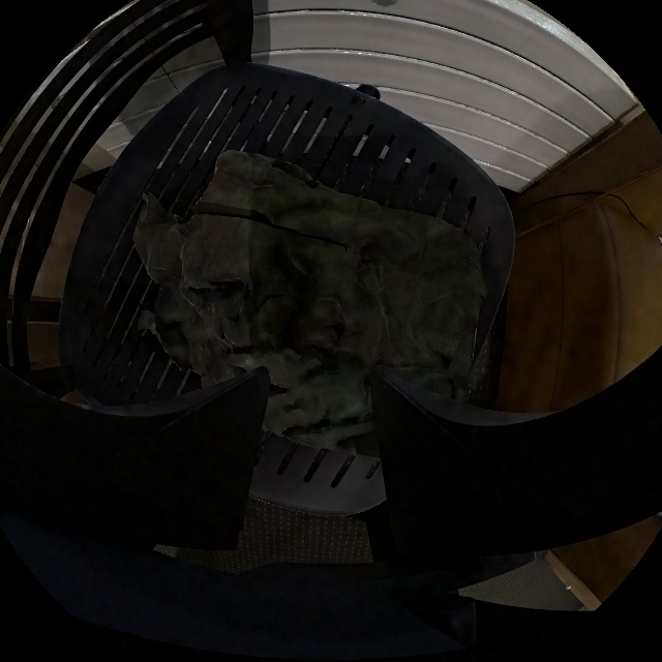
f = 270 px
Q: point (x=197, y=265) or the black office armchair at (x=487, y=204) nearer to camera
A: Point (x=197, y=265).
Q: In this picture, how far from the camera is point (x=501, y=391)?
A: Roughly 22.9 in.
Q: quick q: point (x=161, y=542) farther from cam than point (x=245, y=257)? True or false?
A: False.
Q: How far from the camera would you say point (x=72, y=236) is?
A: Roughly 21.6 in.
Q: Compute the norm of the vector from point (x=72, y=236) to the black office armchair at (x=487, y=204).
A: Roughly 43.1 in.
